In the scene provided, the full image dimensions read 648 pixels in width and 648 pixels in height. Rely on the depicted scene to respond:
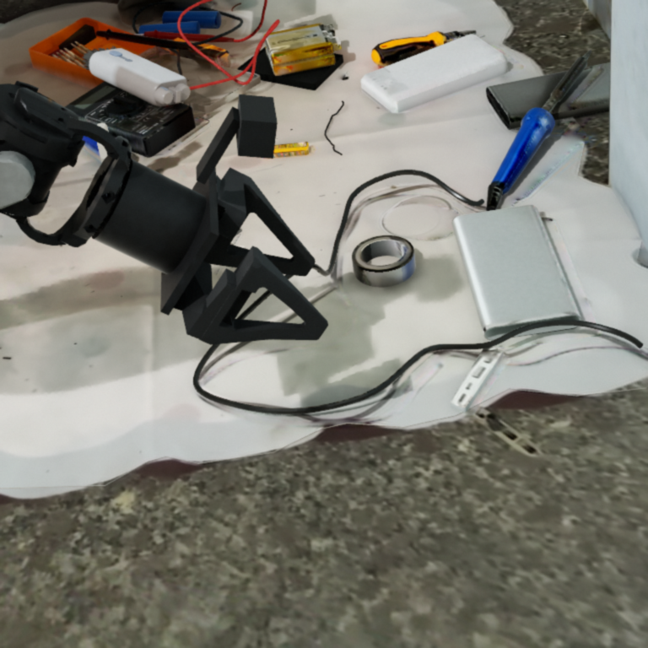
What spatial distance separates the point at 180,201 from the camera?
887 millimetres

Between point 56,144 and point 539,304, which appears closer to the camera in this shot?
point 56,144

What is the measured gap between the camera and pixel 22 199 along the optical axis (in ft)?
2.76

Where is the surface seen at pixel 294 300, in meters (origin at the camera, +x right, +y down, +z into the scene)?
(-0.018, -0.015, 0.885)

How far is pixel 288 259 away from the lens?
0.98 m

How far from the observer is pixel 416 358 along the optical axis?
3.359 ft

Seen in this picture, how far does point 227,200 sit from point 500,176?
0.35 meters

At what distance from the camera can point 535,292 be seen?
1.06 meters

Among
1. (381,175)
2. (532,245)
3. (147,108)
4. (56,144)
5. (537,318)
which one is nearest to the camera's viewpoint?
(56,144)

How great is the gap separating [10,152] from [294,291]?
0.19m

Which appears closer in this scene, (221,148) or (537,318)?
(221,148)

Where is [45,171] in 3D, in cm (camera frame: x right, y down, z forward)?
(-17.1, -9.3, 85.4)

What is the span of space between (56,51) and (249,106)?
0.68 m

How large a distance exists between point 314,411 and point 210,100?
48.9 cm

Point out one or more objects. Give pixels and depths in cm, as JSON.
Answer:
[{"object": "white power bank", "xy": [448, 67], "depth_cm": 134.3}, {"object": "yellow battery pack", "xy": [317, 41], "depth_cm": 138.6}, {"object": "tape roll", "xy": [359, 259], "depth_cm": 111.6}, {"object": "black cord", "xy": [455, 346], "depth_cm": 103.3}, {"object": "silver power bank", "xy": [499, 263], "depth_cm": 109.5}]

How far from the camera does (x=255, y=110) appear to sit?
86.9 centimetres

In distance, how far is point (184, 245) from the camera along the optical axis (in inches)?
34.88

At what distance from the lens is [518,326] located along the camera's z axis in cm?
105.1
